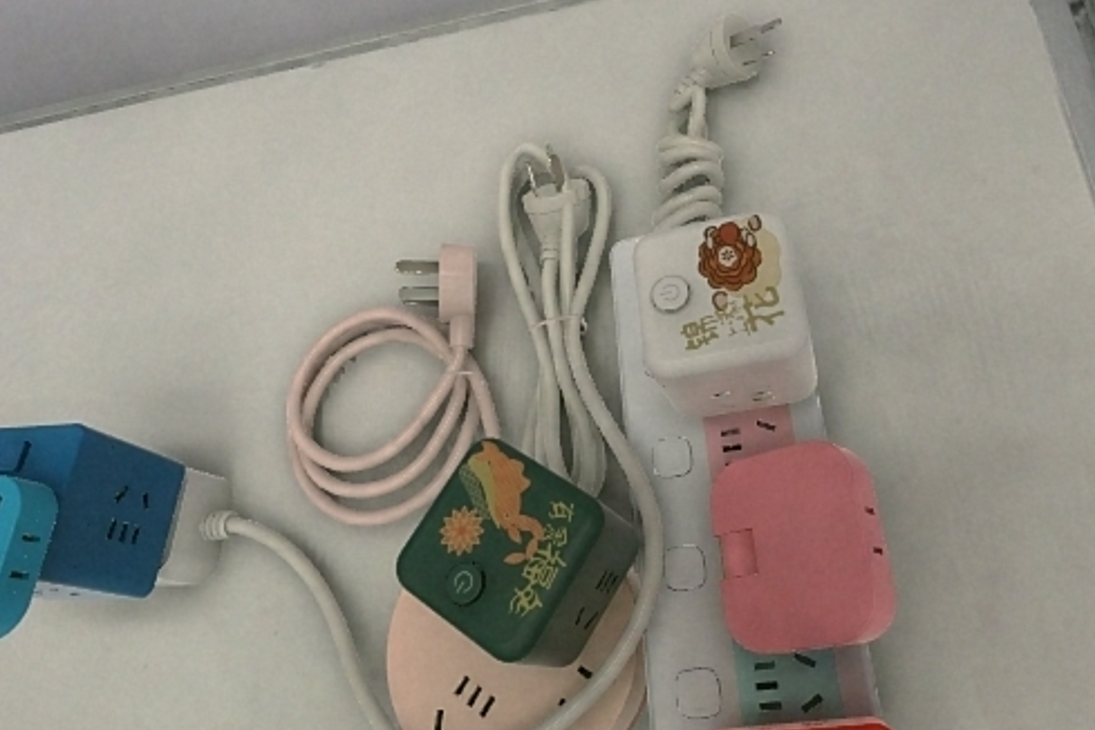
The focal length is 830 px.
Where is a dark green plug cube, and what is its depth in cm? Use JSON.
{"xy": [518, 554], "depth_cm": 26.6}
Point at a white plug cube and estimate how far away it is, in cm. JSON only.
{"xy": [731, 357], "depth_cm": 27.7}
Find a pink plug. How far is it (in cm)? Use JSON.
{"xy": [809, 567], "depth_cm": 27.1}
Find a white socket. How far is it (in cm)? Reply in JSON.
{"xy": [191, 513], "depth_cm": 37.7}
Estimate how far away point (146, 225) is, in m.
0.497
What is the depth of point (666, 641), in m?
0.298
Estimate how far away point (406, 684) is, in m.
0.316
